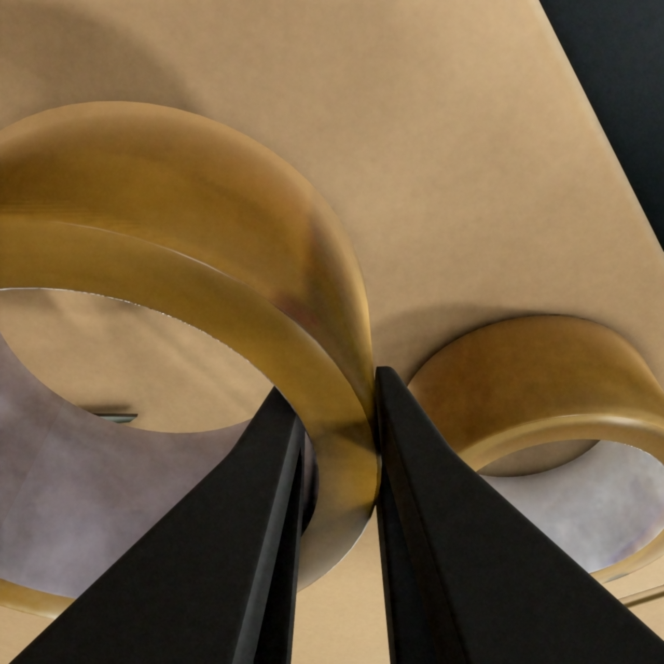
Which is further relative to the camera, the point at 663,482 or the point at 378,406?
the point at 663,482

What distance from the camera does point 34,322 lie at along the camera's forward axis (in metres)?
0.216

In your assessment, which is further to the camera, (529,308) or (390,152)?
(529,308)

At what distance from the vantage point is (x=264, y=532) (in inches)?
2.61

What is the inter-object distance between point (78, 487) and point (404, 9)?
0.140 meters

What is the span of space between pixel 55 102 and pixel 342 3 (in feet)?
0.268

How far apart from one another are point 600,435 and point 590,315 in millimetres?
50

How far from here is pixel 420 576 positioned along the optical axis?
7.0 cm

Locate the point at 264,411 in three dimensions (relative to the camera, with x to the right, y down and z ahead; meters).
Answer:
(-0.010, 0.012, 0.095)

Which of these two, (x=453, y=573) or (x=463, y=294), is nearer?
(x=453, y=573)

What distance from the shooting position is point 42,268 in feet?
0.260

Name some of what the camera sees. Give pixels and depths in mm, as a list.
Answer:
- brown tape roll (97,177): 85 mm

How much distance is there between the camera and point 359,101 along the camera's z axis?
0.559 feet

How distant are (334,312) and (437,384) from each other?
12.2 cm

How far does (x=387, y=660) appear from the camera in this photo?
36.6 cm

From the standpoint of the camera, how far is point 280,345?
0.284ft

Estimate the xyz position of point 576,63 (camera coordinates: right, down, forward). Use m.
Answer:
(0.073, -0.080, 0.186)

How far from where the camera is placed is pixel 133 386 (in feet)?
0.771
